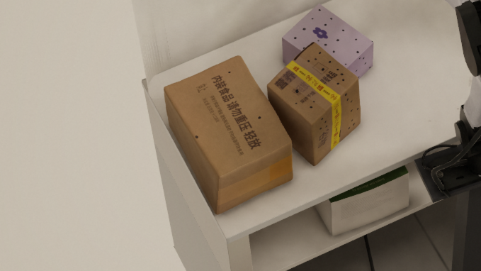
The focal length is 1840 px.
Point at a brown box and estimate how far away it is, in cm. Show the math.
Location: (225, 137)
Edge pixels: (199, 72), (261, 193)
Span in the image = √((261 − 199)² + (193 − 72)²) = 136 px
True span ≈ 25.9 cm
Depth = focal length × true span ÷ span in the image = 1840 × 25.9 ÷ 136 = 350.4 cm
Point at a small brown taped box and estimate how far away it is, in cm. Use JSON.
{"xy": [322, 84], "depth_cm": 346.8}
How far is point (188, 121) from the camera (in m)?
3.46
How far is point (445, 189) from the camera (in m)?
3.48
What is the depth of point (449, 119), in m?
3.60
